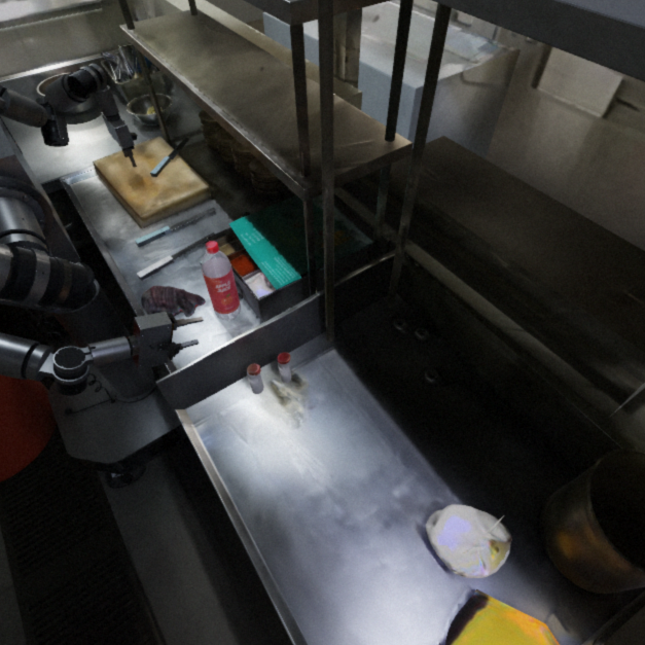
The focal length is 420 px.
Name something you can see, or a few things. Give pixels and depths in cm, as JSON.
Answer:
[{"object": "blue handled knife", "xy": [152, 235], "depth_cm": 149.7}, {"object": "wooden cutting board", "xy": [178, 196], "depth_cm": 157.7}]

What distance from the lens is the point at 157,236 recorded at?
150.4 centimetres

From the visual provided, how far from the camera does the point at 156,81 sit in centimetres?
210.8

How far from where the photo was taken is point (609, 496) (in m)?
0.979

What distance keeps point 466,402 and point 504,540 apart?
1.207 ft

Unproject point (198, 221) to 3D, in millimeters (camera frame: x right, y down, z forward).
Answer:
(-464, -375, 1572)

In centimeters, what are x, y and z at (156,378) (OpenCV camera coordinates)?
(-68.6, 23.0, 175.0)

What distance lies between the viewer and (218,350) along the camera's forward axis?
3.539 feet

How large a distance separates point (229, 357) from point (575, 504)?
0.839 meters

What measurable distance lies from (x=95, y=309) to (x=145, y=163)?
28.70 inches

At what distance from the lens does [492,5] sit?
38.4 cm

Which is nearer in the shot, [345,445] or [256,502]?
[256,502]

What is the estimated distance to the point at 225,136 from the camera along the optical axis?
173.2cm

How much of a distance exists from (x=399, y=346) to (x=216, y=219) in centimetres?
83.3

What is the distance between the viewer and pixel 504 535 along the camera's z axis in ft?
2.917

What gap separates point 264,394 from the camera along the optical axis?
46.45 inches

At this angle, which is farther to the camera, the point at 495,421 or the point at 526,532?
the point at 495,421

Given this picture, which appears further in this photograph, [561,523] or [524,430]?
[524,430]
